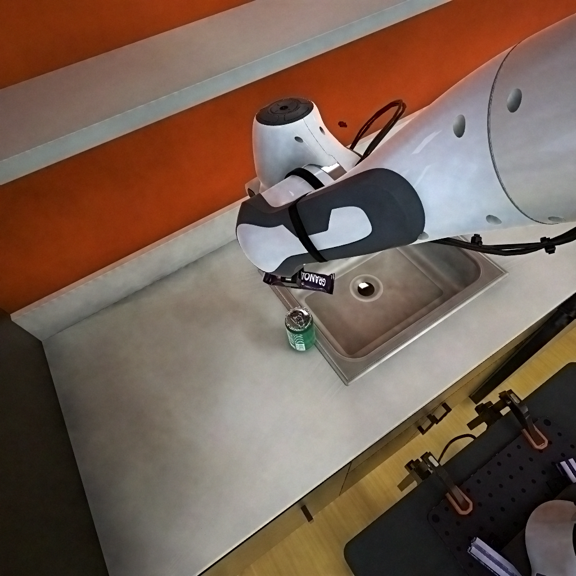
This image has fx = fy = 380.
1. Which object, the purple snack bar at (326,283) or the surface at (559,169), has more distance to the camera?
The purple snack bar at (326,283) is the farther one.
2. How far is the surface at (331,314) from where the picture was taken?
About 39.5 in.
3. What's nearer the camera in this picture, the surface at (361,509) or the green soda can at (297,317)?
The green soda can at (297,317) is nearer the lens.
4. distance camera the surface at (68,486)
The camera is 26.3 in from the surface at (68,486).
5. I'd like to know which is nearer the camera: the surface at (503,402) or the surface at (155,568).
The surface at (155,568), I think.
